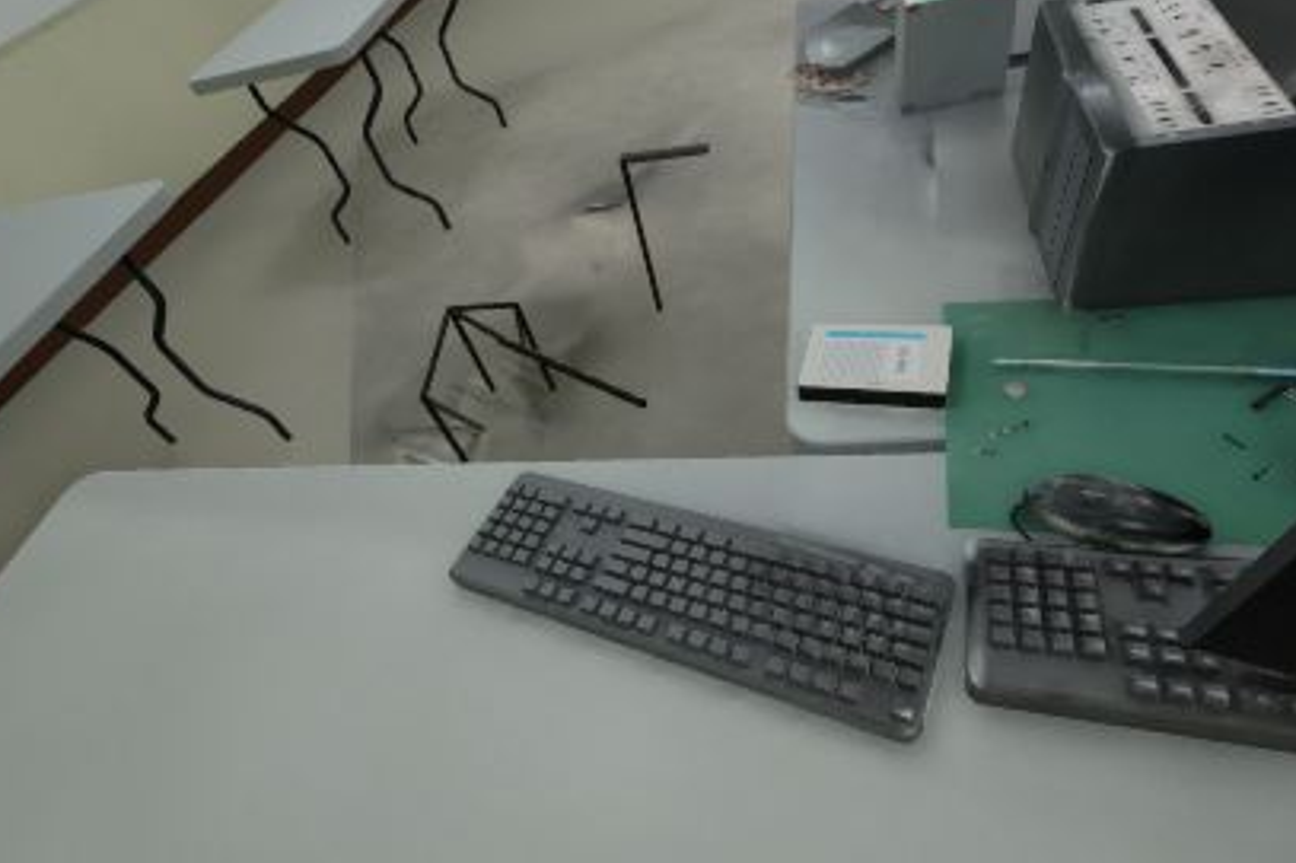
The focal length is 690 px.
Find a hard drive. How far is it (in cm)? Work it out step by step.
Location: (880, 361)
Edges: (803, 359), (948, 368)
Span in pixels = √((948 - 803)² + (368 - 359)²) = 145 px
Physical span ≈ 14.5 cm
Distance = focal length × physical span / span in pixels = 690 × 14.5 / 145 = 69.0 cm
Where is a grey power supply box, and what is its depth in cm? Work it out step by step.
Location: (966, 58)
Edges: (894, 38), (1012, 38)
Span in pixels = 1012 - 894 = 118 px
Physical span ≈ 15.6 cm
Distance = focal length × physical span / span in pixels = 690 × 15.6 / 118 = 91.2 cm
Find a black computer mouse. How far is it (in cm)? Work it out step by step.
Location: (1125, 523)
Edges: (1109, 547), (1115, 477)
Span in pixels = √((1115 - 1109)² + (547 - 477)²) = 70 px
Physical span ≈ 5.9 cm
Distance = focal length × physical span / span in pixels = 690 × 5.9 / 70 = 58.2 cm
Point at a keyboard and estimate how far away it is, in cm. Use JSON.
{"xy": [832, 628], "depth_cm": 56.2}
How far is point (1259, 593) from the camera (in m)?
0.367
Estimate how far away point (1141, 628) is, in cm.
49.7
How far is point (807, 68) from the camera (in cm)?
119.9
